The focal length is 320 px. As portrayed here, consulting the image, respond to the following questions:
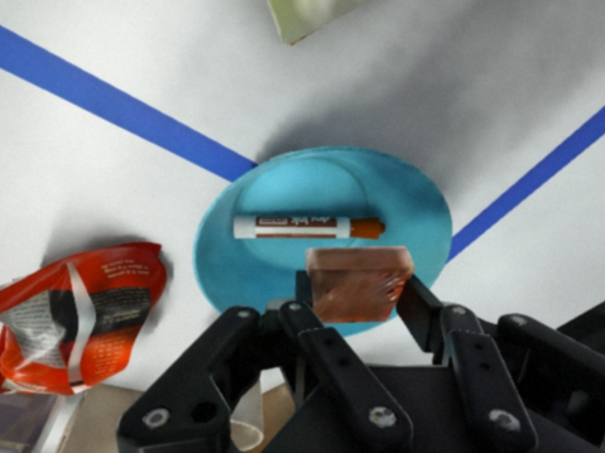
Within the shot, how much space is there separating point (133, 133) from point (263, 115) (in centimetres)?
9.0

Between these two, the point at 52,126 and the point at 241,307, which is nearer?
the point at 241,307

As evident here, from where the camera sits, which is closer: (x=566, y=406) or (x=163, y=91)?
(x=566, y=406)

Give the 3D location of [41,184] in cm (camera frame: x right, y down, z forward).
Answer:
(-19.5, -3.0, 23.2)

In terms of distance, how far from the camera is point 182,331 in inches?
13.92

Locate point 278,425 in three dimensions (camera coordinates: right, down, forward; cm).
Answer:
(-3.4, 26.2, 40.8)

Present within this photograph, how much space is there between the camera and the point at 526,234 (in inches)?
12.56

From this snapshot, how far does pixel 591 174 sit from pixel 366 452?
0.33 metres

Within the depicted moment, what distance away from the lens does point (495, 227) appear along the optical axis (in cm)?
31.0

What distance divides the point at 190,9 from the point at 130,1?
0.03 metres

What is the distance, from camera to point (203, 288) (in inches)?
8.71

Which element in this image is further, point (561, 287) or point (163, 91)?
point (561, 287)

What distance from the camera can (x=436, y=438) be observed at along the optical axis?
2.71 inches

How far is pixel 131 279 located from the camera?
264mm

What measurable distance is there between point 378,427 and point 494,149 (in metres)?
0.26

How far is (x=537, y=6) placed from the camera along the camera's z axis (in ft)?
0.67

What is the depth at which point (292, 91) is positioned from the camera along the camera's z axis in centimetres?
21.4
